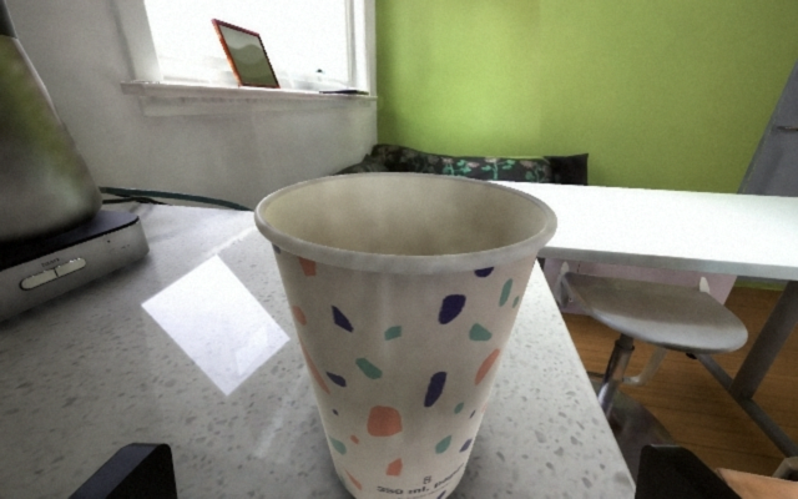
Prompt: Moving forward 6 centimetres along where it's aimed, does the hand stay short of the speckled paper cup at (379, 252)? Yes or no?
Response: Yes

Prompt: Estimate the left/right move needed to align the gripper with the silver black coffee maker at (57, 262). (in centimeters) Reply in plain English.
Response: In the left-right direction, the silver black coffee maker at (57, 262) is displaced from the claw by 24.9 centimetres to the left.

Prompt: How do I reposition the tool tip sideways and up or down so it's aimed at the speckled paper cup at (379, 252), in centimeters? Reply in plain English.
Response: In the plane normal to the approach direction, the tool must move to align with the speckled paper cup at (379, 252) by 0.8 centimetres to the left and 2.6 centimetres up.

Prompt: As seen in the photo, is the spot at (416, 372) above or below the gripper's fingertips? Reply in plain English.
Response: The spot at (416, 372) appears above the gripper's fingertips in the photo.

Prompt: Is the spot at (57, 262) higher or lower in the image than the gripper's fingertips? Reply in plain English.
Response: The spot at (57, 262) is higher in the image.

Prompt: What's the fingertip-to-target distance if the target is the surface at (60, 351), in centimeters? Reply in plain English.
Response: The straight-line distance between the gripper tips and the surface at (60, 351) is 23.6 centimetres.

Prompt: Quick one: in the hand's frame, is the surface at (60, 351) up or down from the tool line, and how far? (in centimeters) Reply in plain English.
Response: In the end effector's frame, the vertical correction needed to align with the surface at (60, 351) is 4.2 centimetres down.

